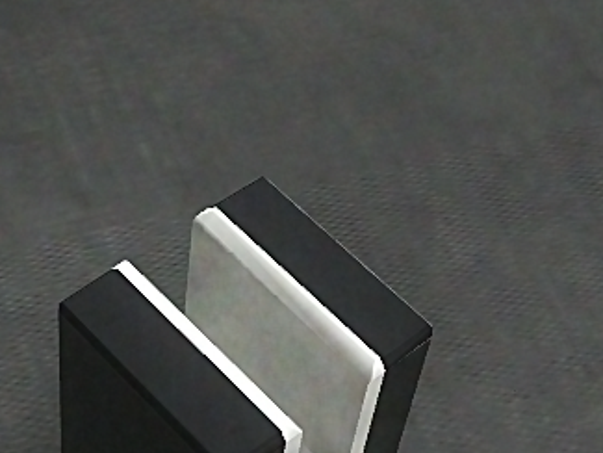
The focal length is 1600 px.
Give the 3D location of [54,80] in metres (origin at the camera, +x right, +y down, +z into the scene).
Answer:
(-0.037, -0.022, 0.241)

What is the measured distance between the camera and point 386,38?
10.02 inches

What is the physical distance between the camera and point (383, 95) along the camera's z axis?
24.6 centimetres

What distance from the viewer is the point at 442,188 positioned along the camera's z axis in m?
0.236

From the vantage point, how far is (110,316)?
0.155 m

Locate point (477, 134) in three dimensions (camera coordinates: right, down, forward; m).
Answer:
(0.026, -0.014, 0.243)

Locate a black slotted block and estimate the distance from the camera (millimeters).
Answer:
(266, 357), 168 millimeters

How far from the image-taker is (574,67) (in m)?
0.254

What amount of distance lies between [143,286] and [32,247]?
66 millimetres

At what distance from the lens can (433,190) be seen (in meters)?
0.235

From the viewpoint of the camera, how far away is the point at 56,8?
251 millimetres

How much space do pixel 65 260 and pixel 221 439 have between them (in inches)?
3.06

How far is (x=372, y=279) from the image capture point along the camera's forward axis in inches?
6.35
